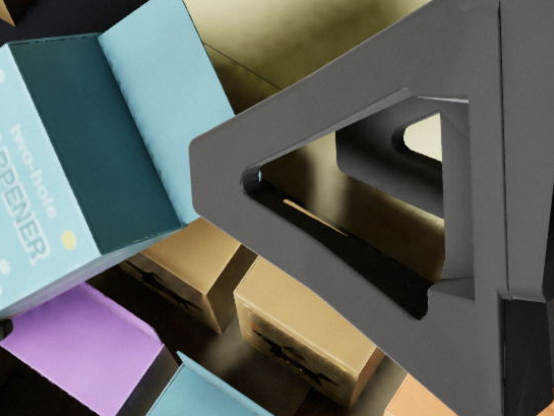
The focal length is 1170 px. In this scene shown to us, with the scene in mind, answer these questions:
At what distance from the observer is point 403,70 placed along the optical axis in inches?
6.95

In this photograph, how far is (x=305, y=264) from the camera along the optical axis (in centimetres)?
20.6

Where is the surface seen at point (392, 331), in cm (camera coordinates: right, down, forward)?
(1.9, 2.0, 18.8)

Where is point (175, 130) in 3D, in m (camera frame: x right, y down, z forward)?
(-0.024, -0.018, 0.270)

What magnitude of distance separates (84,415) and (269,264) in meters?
0.112

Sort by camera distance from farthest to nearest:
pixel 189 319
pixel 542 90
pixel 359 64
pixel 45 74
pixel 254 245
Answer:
pixel 189 319
pixel 45 74
pixel 254 245
pixel 359 64
pixel 542 90

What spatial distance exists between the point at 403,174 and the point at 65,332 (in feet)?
0.582

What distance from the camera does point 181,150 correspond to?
27.0cm

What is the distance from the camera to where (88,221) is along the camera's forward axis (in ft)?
0.818

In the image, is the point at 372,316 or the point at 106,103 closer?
the point at 372,316

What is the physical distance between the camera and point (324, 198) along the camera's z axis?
469 mm

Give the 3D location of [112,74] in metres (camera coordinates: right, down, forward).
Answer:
(-0.039, -0.032, 0.276)

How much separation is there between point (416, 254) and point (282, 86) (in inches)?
3.95

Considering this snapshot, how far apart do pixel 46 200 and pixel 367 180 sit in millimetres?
72

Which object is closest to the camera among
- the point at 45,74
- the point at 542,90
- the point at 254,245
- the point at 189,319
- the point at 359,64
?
the point at 542,90

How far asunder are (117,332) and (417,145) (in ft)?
0.390

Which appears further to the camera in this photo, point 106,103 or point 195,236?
point 195,236

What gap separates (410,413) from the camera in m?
0.387

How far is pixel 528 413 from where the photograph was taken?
0.180 meters

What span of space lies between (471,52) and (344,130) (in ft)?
0.335

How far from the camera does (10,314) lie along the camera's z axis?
294 mm

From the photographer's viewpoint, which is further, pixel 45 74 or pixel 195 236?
pixel 195 236

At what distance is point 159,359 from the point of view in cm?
39.9
